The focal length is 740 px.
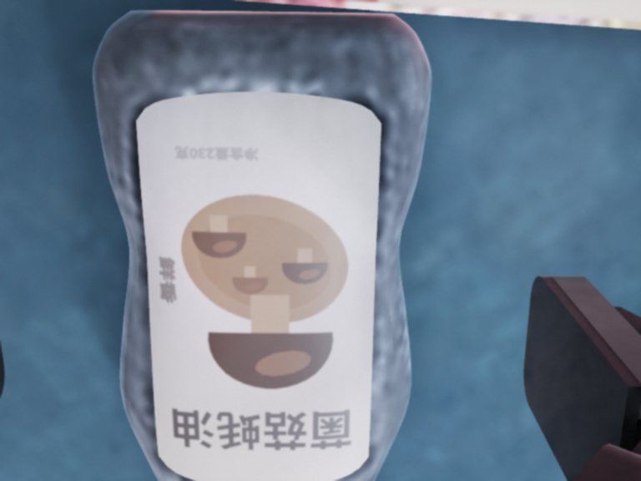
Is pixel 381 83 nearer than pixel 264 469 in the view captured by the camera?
Yes

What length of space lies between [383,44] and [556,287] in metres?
0.06

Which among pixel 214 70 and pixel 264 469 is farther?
pixel 264 469

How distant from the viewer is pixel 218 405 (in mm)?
157

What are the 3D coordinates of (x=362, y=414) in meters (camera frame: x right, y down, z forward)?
(0.009, 0.038, 0.160)

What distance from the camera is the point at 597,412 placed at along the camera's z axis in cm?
8.9

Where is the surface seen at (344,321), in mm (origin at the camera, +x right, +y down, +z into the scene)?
(5, 17, 152)

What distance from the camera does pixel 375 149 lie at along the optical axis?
143 mm

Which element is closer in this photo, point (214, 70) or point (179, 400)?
point (214, 70)

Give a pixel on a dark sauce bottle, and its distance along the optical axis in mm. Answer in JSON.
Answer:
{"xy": [279, 256], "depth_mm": 147}

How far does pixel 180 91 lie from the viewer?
138 mm

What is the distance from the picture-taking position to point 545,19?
0.451 ft

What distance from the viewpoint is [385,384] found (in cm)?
16.1

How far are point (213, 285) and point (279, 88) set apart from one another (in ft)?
0.14

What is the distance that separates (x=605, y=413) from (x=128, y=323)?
106 mm

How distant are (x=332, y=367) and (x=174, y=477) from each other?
46 millimetres

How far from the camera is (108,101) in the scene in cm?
14.3

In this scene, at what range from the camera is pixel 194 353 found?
0.505 ft
